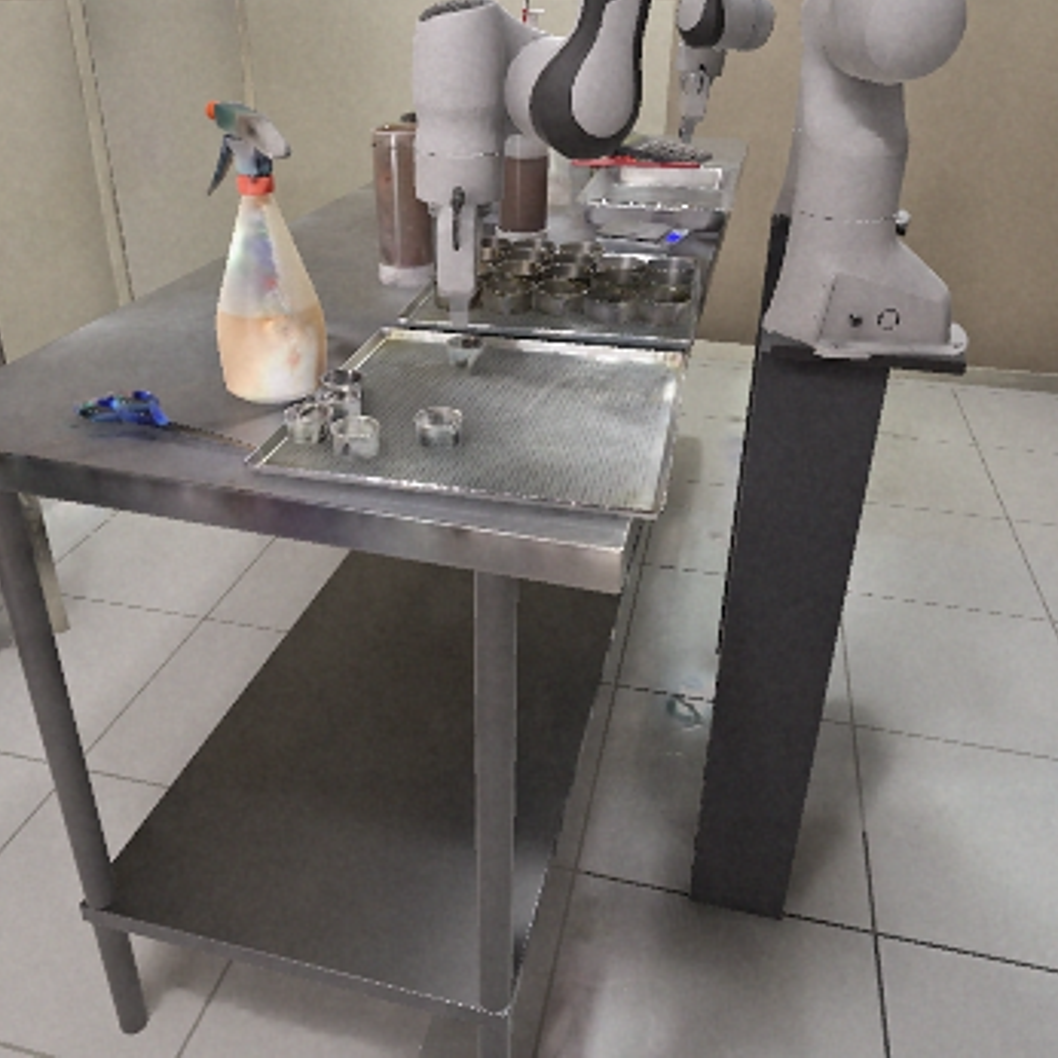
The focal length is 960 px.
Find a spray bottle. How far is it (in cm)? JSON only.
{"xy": [282, 313], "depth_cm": 90.7}
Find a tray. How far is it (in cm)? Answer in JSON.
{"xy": [710, 197], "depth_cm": 180.8}
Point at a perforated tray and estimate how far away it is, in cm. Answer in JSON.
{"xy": [527, 417], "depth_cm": 91.4}
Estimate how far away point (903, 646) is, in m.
2.066
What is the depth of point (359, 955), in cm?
113.6
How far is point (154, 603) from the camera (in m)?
2.177
